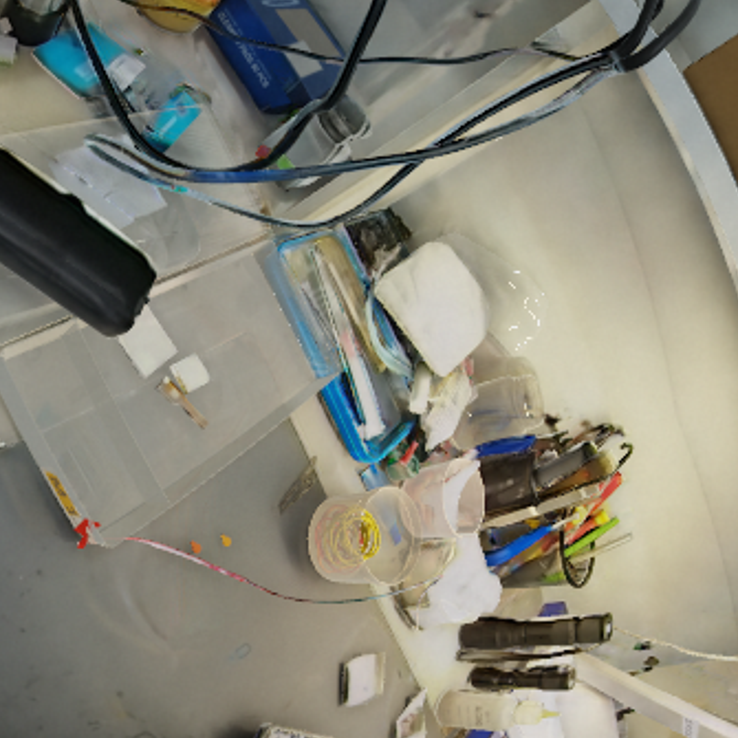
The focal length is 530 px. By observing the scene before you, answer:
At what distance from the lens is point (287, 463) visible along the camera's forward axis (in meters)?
0.348

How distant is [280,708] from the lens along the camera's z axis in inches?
11.75

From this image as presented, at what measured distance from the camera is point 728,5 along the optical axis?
0.946 ft

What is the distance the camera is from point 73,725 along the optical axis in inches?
7.98

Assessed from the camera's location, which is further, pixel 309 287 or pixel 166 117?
pixel 309 287

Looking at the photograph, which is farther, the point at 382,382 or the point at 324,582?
the point at 382,382

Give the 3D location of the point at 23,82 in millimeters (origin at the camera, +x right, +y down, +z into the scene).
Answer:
(-195, -159, 222)

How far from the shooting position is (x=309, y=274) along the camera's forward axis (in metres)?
0.406

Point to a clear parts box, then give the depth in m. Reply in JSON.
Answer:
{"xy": [89, 380], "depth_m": 0.241}

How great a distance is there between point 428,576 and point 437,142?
316 mm

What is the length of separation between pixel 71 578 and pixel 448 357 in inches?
12.71

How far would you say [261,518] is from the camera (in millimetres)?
322

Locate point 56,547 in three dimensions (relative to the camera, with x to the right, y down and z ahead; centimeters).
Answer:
(-14.5, 9.7, 22.2)

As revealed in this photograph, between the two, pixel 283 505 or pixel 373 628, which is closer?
pixel 283 505

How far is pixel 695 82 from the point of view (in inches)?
8.70

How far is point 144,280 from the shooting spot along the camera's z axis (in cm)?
23.3

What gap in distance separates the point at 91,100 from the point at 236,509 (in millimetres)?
269

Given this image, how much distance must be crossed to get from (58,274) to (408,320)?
28.4 centimetres
